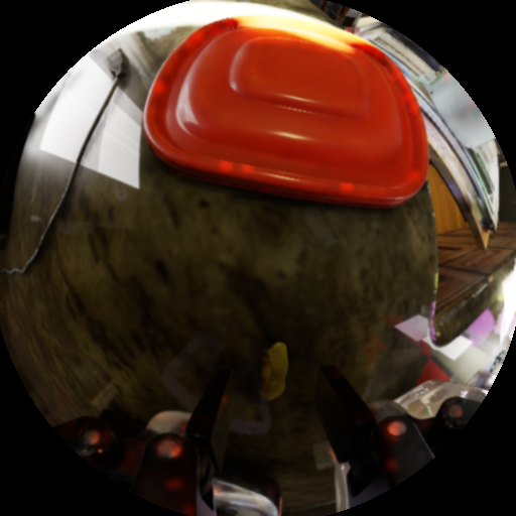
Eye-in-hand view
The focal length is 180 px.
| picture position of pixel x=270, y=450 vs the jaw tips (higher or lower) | lower |
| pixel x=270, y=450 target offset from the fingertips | right: 0.3 cm, down: 9.5 cm, forward: 2.6 cm |
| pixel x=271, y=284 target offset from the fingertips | left: 0.1 cm, up: 4.4 cm, forward: 0.8 cm |
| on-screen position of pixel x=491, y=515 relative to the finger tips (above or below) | below |
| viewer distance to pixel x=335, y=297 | 7.4 cm |
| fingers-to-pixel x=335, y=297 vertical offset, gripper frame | up: 3.7 cm |
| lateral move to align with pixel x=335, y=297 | right: 2.7 cm |
